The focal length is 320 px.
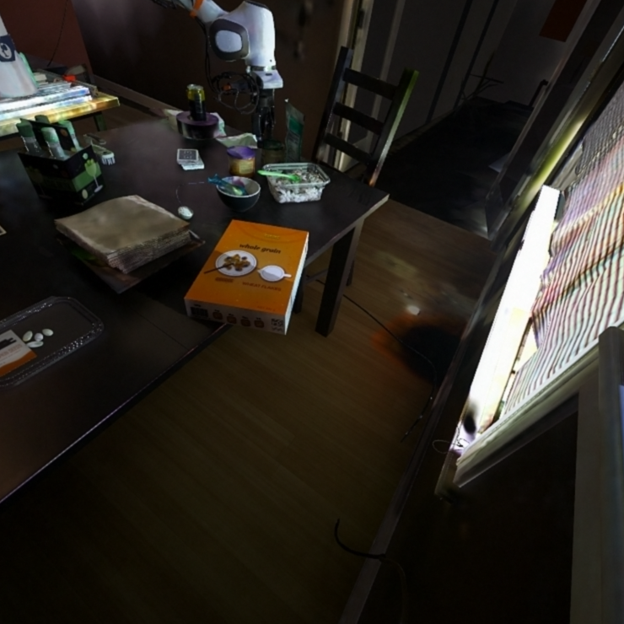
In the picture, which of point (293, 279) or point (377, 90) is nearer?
point (293, 279)

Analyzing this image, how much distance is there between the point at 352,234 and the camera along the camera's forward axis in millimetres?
1168

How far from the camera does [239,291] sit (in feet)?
2.022

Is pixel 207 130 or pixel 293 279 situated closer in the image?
pixel 293 279

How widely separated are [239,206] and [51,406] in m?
0.598

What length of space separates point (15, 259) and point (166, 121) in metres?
0.907

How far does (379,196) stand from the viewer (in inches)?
43.01

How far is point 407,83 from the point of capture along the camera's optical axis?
1.217 m

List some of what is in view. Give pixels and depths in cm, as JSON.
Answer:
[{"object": "chair", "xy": [378, 128], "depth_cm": 136.5}, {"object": "dark flat slab", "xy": [124, 281], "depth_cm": 61.2}, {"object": "white scrub brush", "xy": [100, 155], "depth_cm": 96.5}, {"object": "food can", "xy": [234, 166], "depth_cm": 102.2}]

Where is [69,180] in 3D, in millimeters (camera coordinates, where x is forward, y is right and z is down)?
(773, -576, -314)

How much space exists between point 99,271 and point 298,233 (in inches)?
16.55

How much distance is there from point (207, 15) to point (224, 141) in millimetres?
352

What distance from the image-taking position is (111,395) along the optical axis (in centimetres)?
49.6

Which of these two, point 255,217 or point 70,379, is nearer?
point 70,379

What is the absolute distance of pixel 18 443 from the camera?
433mm

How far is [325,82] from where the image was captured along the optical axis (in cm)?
243.6

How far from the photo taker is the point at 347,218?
37.92 inches

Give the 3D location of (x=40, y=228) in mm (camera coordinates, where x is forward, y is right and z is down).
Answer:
(742, -619, -190)
